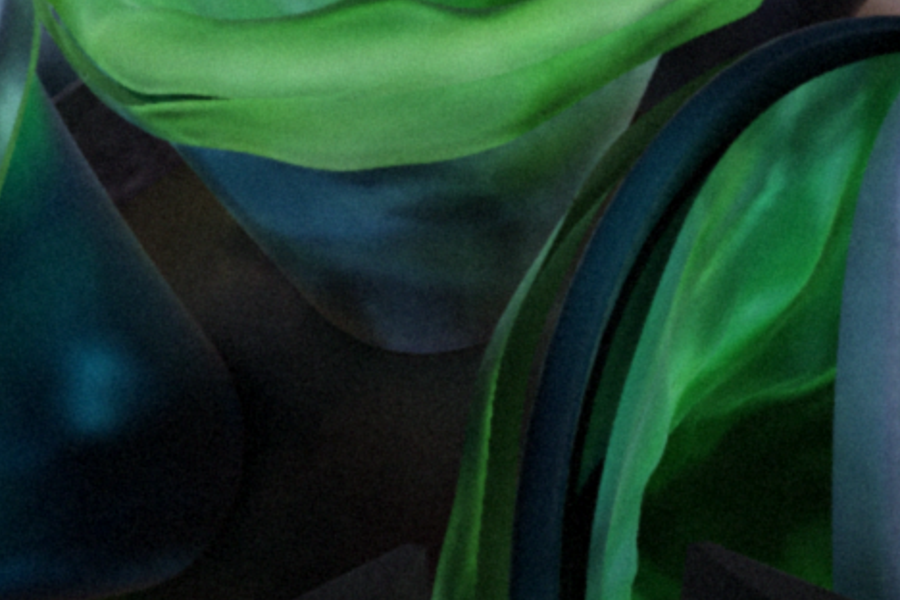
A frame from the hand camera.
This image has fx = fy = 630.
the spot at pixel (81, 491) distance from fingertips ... 19 cm
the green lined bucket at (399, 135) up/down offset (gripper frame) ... up: 6 cm
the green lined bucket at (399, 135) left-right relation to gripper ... left
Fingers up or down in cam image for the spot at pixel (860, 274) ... up
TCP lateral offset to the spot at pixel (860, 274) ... right: 4 cm
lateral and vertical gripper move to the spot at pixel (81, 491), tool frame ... left: 16 cm; down: 5 cm
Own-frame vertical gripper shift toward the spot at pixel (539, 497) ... up
